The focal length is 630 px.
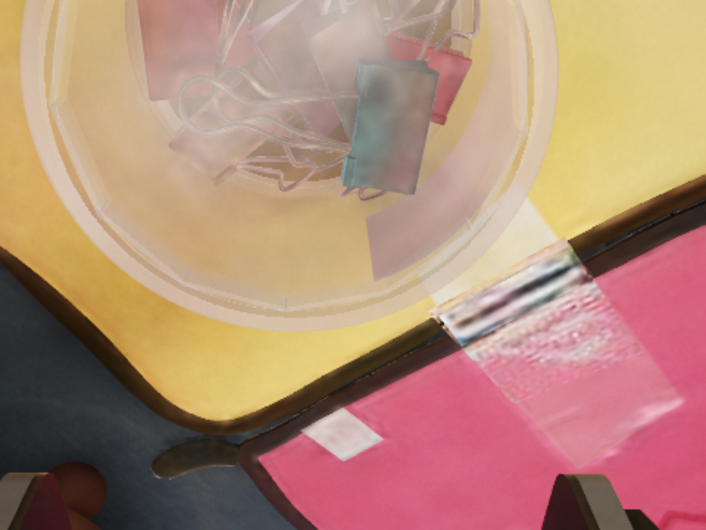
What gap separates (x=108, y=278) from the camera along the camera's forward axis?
0.214 m

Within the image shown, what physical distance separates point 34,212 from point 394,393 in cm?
14.5

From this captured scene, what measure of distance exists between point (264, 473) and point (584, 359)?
0.452 ft

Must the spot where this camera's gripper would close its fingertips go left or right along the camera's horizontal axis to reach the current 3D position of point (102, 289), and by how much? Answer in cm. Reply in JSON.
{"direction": "left", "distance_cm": 7.8}

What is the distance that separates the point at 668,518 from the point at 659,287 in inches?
5.21

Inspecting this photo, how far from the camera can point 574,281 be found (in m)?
0.222

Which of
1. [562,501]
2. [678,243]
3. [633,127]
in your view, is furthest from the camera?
[678,243]

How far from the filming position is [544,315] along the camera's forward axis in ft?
0.754

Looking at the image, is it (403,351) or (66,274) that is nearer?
(66,274)

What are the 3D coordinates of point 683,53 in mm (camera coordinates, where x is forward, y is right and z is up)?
(183, 92, 59)

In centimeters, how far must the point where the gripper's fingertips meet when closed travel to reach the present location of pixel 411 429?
14.9

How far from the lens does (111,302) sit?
21.9 cm

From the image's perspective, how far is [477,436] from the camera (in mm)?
262

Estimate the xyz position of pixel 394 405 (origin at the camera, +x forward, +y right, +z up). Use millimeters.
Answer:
(251, 16, -55)

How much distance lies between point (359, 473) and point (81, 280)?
140 millimetres

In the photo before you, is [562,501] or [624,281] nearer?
[562,501]

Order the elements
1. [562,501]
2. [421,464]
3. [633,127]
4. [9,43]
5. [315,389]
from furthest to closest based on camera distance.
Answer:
[421,464] > [315,389] > [633,127] > [9,43] > [562,501]

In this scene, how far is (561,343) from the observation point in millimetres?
237

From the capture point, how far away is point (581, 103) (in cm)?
19.0

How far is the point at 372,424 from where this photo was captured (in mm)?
256

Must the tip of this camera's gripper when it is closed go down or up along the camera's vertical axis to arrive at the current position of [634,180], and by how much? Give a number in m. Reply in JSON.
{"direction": "up", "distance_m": 0.066}

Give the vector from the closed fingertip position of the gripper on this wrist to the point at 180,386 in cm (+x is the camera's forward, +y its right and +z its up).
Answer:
(12.5, -5.8, -0.8)

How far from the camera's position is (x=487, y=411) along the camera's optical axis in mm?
255

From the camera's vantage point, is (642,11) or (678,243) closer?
(642,11)

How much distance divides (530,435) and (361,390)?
2.92 inches

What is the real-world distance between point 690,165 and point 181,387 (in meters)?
0.191

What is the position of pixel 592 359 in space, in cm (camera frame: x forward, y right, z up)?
(24.2, 8.9, -3.5)
